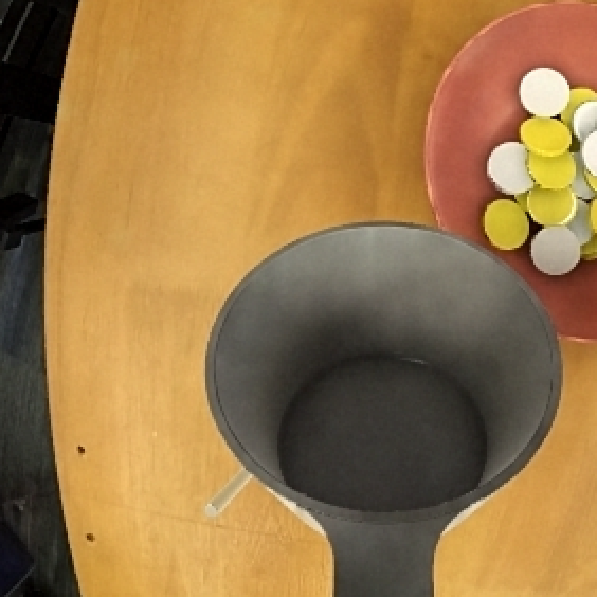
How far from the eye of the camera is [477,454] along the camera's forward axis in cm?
15.1

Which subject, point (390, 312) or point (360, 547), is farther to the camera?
point (390, 312)

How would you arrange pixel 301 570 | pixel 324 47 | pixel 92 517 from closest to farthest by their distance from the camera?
pixel 324 47
pixel 301 570
pixel 92 517

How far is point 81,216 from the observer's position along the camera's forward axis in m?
0.318

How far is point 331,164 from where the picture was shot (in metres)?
0.287

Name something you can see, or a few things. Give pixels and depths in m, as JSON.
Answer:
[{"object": "grey measuring cup", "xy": [403, 437], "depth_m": 0.159}, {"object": "white disc", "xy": [540, 87], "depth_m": 0.246}]

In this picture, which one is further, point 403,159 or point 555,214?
point 403,159

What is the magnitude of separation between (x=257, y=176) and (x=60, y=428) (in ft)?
0.751

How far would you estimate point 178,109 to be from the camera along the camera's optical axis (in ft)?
0.974

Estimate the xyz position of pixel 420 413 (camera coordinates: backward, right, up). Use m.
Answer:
(-0.164, 0.041, -0.038)

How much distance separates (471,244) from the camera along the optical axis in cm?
13.4

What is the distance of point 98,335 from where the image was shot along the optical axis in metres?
0.328

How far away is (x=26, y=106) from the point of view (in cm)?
74.2

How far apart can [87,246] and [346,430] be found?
23.5 centimetres

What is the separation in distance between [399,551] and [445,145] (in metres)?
0.217

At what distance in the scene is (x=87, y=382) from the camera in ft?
1.100

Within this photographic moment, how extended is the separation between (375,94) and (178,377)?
210 millimetres

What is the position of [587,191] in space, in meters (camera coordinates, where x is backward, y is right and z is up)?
(-0.254, 0.160, 0.067)
